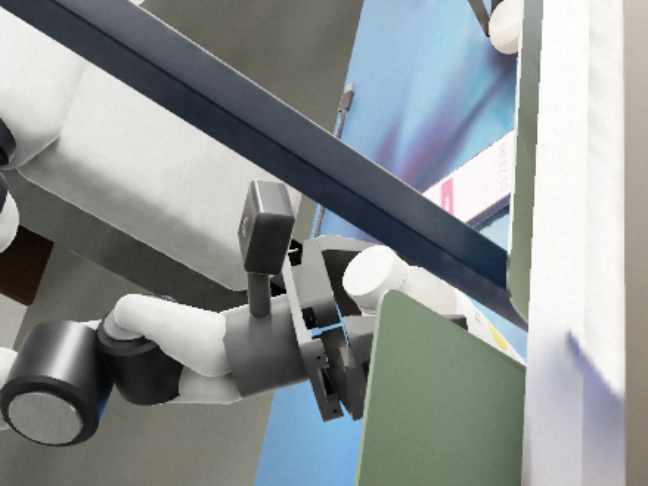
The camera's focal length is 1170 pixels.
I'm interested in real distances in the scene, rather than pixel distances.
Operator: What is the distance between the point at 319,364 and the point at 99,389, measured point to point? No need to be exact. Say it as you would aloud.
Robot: Fifteen centimetres.
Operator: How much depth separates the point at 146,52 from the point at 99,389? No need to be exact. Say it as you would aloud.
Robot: Twenty-seven centimetres.
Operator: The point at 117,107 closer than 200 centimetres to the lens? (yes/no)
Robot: Yes.
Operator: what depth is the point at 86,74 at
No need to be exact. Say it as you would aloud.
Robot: One hundred fifteen centimetres.
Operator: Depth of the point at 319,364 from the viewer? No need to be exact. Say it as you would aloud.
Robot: Sixty-nine centimetres.
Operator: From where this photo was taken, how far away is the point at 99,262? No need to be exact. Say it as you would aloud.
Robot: One hundred thirty-five centimetres.
